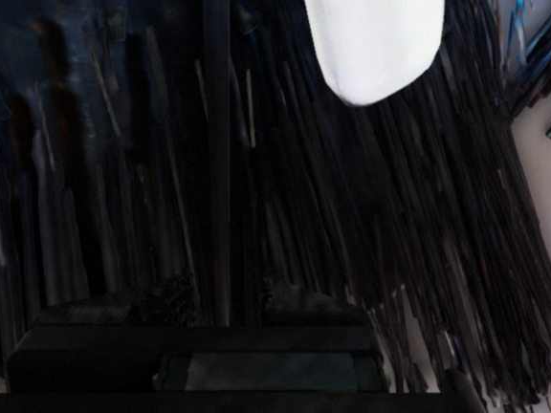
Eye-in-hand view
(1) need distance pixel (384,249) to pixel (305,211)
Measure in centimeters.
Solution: About 3.7 cm apart.
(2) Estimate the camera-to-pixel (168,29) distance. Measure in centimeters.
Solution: Close to 21.7 cm.
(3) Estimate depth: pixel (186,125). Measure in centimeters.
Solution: Around 22.7 cm.
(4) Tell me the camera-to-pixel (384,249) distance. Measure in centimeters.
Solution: It's about 24.2 cm away.
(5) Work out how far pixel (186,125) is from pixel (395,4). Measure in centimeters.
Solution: They're about 14.5 cm apart.
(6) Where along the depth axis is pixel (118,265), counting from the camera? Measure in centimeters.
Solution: Roughly 23.1 cm.
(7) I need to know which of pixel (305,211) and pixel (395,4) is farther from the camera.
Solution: Farther: pixel (305,211)
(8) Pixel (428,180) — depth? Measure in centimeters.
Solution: Close to 23.2 cm.
